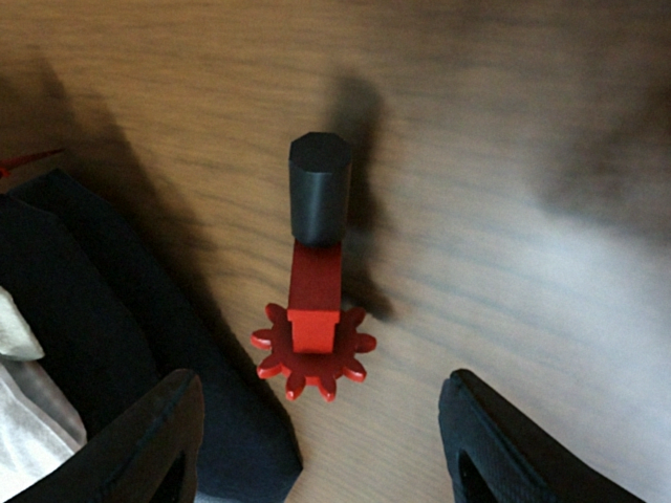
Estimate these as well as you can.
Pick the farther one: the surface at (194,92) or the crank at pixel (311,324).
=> the surface at (194,92)
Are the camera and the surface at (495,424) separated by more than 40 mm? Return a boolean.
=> true
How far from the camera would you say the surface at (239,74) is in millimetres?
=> ~160 mm
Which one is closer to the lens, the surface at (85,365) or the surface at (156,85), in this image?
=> the surface at (156,85)
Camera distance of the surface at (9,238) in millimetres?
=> ~210 mm
